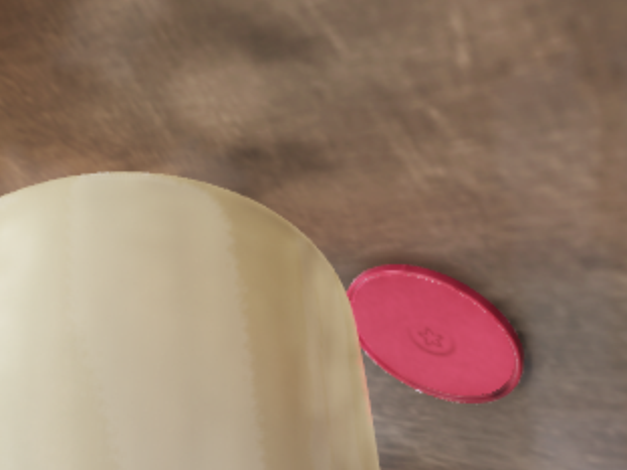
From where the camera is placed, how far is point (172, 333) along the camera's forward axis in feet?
0.45

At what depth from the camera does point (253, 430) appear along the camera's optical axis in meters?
0.13

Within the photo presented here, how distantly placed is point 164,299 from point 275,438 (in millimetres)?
28

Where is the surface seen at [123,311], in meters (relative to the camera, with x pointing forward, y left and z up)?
(0.140, 0.028, -0.011)

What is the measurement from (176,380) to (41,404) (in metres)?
0.02

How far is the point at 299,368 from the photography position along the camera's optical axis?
146 mm

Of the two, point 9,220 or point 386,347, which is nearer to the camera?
point 9,220

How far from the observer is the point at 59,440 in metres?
0.12

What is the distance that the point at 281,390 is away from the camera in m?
0.14

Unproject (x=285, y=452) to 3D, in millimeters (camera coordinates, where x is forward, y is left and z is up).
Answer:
(131, 4, -30)

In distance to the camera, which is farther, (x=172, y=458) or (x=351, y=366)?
(x=351, y=366)

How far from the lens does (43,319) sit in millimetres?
139

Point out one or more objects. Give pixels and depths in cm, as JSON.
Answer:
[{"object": "red round coaster", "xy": [440, 351], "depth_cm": 44.5}]

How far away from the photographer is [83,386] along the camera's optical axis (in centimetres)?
12.9

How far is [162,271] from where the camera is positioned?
14.7 centimetres

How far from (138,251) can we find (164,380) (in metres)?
0.03

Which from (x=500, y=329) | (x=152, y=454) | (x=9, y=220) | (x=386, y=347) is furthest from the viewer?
(x=386, y=347)
